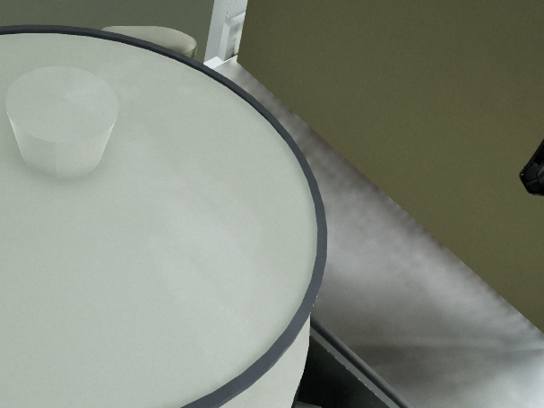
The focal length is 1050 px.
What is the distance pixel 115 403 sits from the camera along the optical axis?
1.199 feet

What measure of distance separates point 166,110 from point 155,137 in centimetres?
1.9

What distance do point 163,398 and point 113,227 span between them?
0.212ft

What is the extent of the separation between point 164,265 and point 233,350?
0.04 meters

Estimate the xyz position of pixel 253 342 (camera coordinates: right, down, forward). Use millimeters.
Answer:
(-7, 52, 394)

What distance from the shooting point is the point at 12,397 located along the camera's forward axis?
0.36m

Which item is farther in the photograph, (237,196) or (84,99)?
(237,196)

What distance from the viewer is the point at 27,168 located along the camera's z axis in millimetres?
391

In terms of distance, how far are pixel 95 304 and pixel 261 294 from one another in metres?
0.07

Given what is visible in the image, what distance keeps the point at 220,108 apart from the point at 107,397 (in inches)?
5.87

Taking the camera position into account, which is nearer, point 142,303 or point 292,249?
point 142,303

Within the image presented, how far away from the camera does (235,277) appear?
1.314 feet

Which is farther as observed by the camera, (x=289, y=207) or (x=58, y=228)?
(x=289, y=207)

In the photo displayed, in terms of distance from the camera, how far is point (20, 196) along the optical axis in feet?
1.26

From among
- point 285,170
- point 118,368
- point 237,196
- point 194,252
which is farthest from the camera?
point 285,170

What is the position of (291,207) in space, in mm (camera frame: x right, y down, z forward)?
(8, 1, 439)

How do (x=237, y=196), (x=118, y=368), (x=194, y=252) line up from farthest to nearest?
(x=237, y=196)
(x=194, y=252)
(x=118, y=368)

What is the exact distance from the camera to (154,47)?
493mm

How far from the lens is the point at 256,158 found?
0.45 m

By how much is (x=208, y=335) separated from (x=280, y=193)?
0.264 feet

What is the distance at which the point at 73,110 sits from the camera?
0.38m

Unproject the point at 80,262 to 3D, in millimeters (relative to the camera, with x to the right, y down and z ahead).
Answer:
(-68, 21, 374)

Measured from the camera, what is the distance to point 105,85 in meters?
0.39
